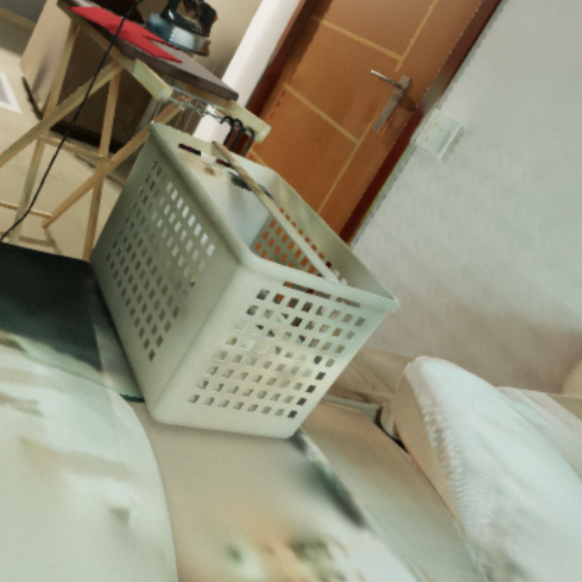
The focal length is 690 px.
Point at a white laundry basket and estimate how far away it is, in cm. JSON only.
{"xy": [207, 334], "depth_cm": 89.2}
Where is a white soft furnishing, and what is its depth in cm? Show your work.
Pixel: (494, 472)
Opposite edges: (452, 515), (558, 452)
Span in pixels = sqrt((558 - 452)^2 + (515 - 452)^2) = 123 px
Real span ≈ 19.8 cm
Distance = focal length * real span / span in pixels = 690 * 19.8 / 123 = 111.1 cm
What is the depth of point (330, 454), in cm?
111.1
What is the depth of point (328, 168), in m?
2.531
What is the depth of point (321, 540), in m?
0.904
